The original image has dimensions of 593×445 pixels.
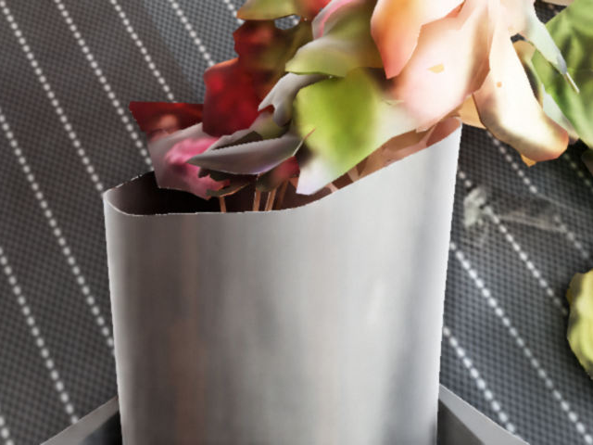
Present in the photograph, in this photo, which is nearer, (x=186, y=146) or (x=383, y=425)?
(x=383, y=425)

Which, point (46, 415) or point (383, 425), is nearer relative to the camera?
point (383, 425)

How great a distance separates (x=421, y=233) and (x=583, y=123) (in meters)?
0.092

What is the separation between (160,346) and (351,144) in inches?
1.93

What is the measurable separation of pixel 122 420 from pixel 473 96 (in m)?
0.102

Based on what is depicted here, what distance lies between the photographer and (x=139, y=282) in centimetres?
7.2

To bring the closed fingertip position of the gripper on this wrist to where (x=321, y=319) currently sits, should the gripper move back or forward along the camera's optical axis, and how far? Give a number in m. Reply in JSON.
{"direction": "back", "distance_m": 0.041}

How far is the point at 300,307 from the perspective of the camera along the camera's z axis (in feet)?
0.214

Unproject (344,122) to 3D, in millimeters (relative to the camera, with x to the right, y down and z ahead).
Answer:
(8, -17, 67)

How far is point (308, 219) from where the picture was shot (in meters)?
0.066

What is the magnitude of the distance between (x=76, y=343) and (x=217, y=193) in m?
0.092

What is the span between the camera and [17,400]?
0.417 feet

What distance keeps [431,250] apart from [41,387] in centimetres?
13.0

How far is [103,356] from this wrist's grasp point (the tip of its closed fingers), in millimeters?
66

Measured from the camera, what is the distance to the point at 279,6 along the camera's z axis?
0.096 metres

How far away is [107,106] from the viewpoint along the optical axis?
0.153 metres

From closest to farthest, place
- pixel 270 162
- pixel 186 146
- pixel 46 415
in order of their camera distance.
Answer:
pixel 270 162 < pixel 186 146 < pixel 46 415

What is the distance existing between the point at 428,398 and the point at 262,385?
0.122ft

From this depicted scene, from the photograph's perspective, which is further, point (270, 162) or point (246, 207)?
point (246, 207)

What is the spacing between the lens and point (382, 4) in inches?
2.57

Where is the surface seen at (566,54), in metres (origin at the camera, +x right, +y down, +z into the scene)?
(0.094, -0.058, 0.132)

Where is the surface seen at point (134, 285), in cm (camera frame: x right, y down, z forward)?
(-3.0, 1.2, 7.3)

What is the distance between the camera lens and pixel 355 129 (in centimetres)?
6.7

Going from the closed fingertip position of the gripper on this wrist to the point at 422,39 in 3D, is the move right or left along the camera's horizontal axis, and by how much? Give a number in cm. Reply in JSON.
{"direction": "right", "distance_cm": 2.6}

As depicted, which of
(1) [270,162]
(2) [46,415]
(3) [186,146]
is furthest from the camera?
(2) [46,415]

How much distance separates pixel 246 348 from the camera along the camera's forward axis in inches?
2.56

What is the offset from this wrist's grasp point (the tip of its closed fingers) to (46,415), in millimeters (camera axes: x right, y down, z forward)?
(-77, 15, 20)
